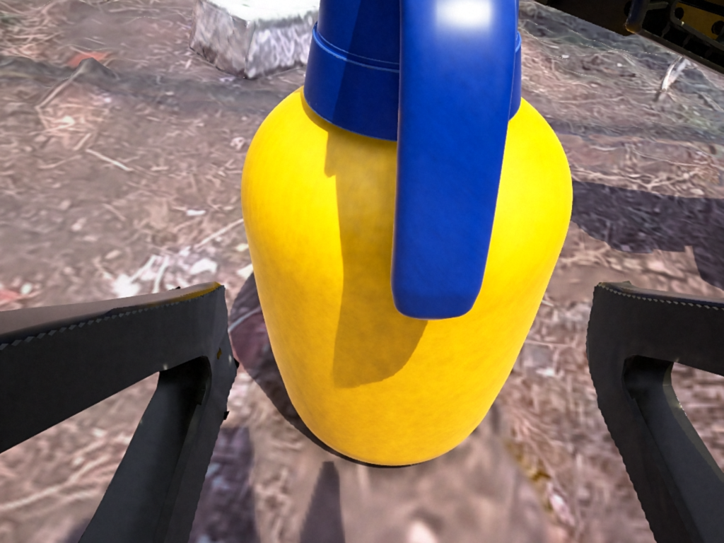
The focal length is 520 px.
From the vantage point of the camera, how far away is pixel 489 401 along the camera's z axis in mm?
248

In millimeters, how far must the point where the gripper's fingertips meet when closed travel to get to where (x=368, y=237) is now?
81

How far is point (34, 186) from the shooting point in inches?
16.00

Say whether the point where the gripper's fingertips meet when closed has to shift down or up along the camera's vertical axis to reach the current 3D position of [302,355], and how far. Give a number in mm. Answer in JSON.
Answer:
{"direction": "down", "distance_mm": 27}

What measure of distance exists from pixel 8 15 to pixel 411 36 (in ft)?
2.28

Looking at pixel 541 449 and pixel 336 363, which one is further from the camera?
pixel 541 449

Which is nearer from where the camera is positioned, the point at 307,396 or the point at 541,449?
the point at 307,396

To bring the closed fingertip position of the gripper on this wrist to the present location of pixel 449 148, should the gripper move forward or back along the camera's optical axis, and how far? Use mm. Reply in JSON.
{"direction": "forward", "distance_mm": 29}

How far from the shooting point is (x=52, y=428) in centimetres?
27.5

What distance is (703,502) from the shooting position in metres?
0.06

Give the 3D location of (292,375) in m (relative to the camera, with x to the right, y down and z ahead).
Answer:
(-0.032, 0.048, 0.239)

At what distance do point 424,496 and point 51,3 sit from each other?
0.70 m

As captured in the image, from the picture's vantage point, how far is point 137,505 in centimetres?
6.2

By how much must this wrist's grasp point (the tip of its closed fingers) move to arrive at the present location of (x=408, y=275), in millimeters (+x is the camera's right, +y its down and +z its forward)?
(4, -7, 47)

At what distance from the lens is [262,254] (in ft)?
0.64

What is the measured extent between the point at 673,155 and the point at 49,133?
2.010 feet

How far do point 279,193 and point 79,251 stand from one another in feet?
0.84

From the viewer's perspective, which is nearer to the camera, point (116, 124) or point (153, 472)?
point (153, 472)

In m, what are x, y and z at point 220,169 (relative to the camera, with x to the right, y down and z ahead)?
(-0.127, -0.092, 0.467)

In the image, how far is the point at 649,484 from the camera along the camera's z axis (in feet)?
0.22

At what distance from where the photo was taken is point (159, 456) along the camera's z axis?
6.7 centimetres

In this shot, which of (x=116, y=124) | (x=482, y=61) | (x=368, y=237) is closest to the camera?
(x=482, y=61)

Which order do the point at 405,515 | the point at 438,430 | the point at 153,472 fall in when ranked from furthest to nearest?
1. the point at 405,515
2. the point at 438,430
3. the point at 153,472

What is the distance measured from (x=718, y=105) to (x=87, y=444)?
0.85 metres

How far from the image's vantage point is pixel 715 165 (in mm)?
543

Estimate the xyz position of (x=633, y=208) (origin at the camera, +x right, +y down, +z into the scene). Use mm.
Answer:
(245, -57, 469)

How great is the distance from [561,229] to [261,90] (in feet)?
1.51
